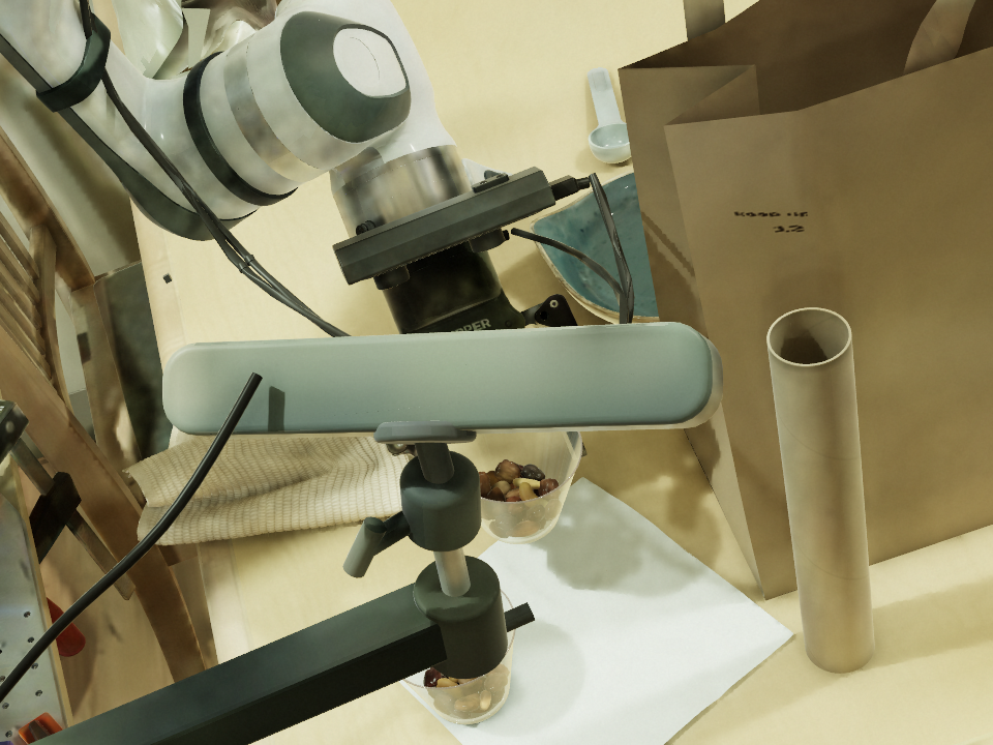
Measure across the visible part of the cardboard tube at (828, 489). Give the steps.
True span ≈ 4.2 cm
Endpoints: (786, 495), (862, 485)
Span in the image = √((862 − 786)² + (495 − 485)²) = 77 px
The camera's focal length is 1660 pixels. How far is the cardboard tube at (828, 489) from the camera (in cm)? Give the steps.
Depth = focal length × true span ÷ span in the image = 1660 × 4.2 ÷ 77 = 90.5 cm
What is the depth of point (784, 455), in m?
0.919
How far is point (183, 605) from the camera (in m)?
1.861
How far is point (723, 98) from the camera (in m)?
0.915
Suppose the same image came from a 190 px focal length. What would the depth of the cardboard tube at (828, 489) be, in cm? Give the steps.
Depth = focal length × true span ÷ span in the image = 190 × 4.2 ÷ 77 = 10.4 cm
